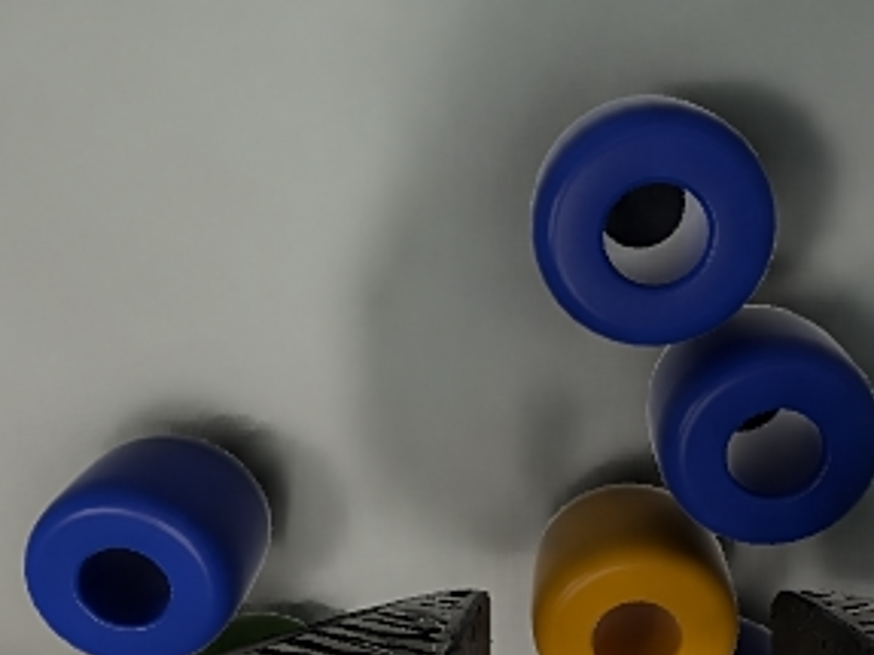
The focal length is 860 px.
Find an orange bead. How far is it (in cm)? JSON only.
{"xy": [604, 626], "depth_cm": 12.1}
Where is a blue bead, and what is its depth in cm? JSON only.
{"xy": [187, 504], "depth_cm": 10.8}
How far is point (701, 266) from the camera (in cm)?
9.5
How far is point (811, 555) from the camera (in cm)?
13.0
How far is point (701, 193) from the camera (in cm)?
9.2
